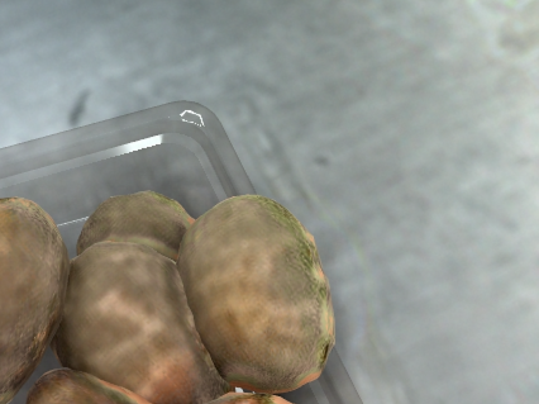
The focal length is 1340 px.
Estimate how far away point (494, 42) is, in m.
0.39
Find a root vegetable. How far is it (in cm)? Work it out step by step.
Location: (123, 302)
Endpoints: (63, 367), (188, 307)
Size in the image = sqrt((188 - 63)**2 + (367 - 307)**2) = 139 px
Real size ~ 3.6 cm
Distance from the camera = focal length * real size / size in the image = 1340 * 3.6 / 139 = 34.7 cm
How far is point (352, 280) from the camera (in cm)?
36.9
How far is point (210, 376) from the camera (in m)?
0.33
